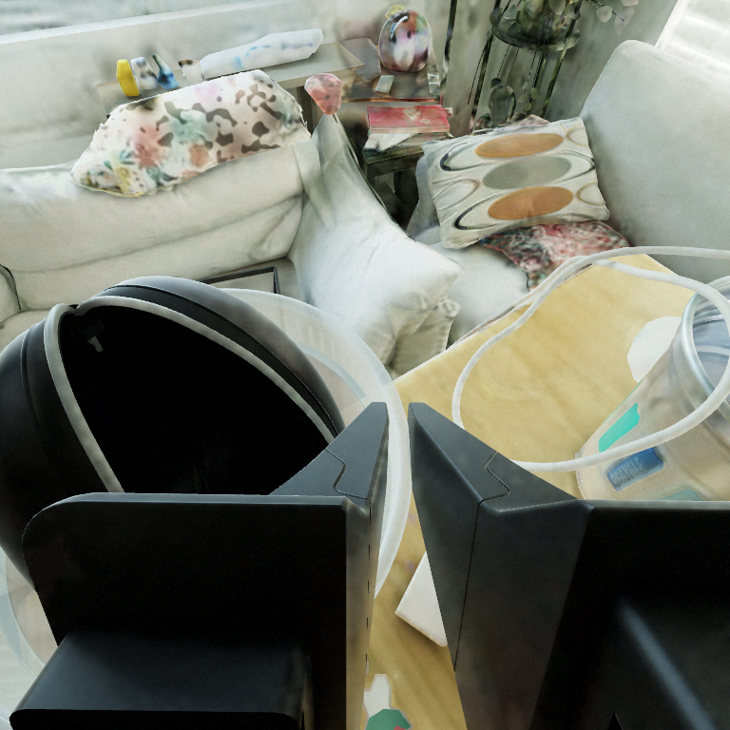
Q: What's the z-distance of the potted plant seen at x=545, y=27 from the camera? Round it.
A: ~114 centimeters
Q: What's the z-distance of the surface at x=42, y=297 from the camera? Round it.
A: ~110 centimeters
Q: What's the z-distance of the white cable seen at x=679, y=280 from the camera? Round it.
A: ~16 centimeters
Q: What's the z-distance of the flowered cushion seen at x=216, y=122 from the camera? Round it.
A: ~102 centimeters
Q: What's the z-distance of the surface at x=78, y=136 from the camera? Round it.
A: ~125 centimeters
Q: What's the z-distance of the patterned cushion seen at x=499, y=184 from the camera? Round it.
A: ~106 centimeters
